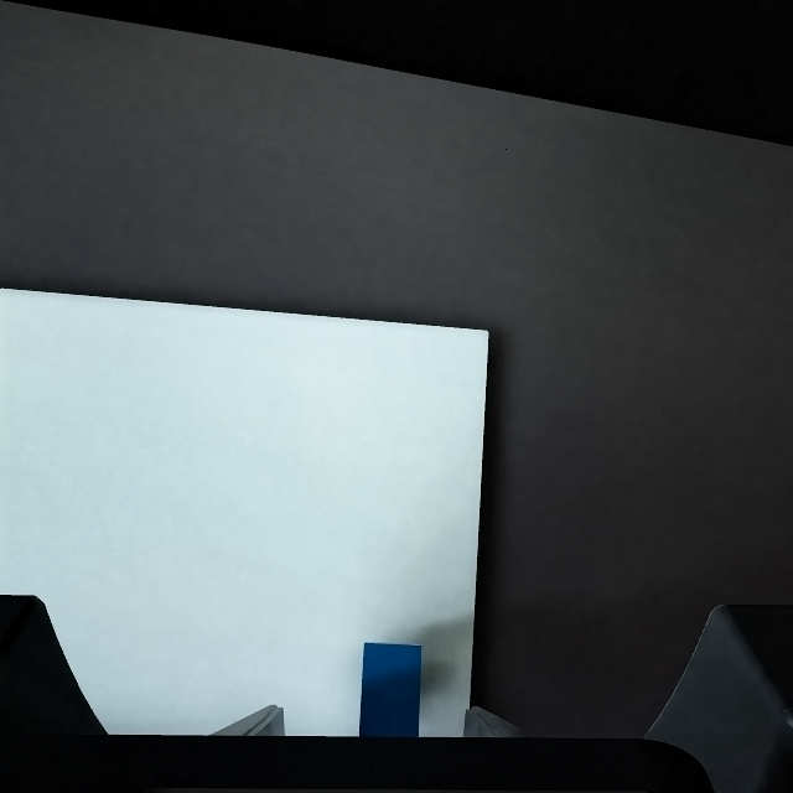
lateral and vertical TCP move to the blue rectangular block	0.002 m right; 0.004 m up
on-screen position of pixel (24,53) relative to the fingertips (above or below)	above
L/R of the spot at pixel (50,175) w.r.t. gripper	left
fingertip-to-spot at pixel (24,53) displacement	0.104 m left; 0.109 m up; 0.150 m forward
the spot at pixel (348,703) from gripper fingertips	0.028 m
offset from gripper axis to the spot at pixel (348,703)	0.006 m left; 0.018 m down
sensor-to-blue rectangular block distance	0.158 m
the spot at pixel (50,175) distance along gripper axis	0.122 m
